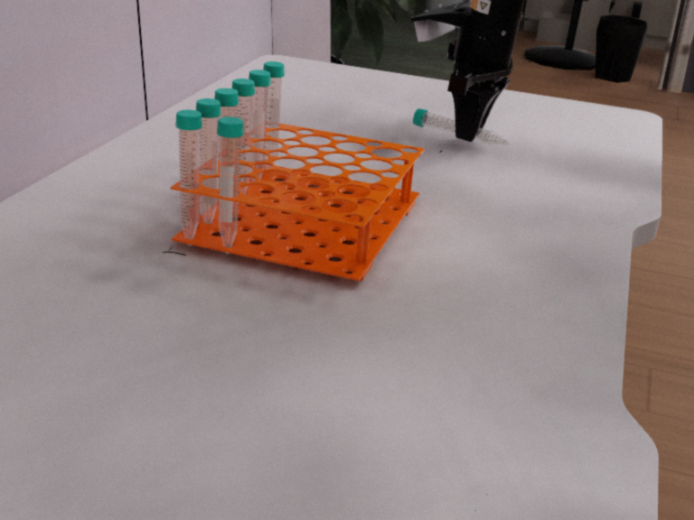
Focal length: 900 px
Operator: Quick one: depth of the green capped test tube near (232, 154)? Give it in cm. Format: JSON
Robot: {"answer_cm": 72.3}
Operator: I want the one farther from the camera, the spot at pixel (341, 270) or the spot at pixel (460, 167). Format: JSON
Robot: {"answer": "spot at pixel (460, 167)"}
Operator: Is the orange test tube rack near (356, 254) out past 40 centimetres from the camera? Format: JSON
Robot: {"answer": true}
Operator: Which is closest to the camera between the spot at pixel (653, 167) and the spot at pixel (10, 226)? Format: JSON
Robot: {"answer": "spot at pixel (10, 226)"}
